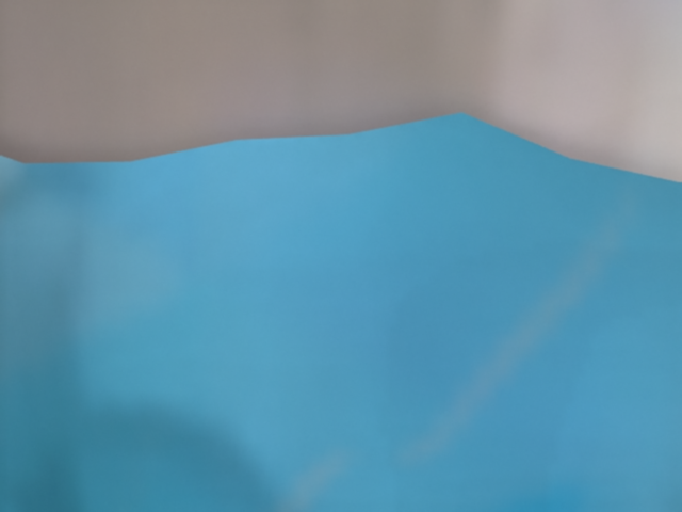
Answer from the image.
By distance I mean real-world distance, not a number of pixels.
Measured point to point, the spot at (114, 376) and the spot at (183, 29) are 0.023 metres apart.
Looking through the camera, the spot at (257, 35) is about 0.032 metres away.
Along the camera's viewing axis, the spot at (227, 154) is 0.032 metres out.
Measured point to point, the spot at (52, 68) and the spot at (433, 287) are 0.028 metres apart.
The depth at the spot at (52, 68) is 0.032 metres.
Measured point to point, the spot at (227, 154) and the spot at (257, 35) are 0.007 metres apart.
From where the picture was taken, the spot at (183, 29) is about 0.032 metres away.
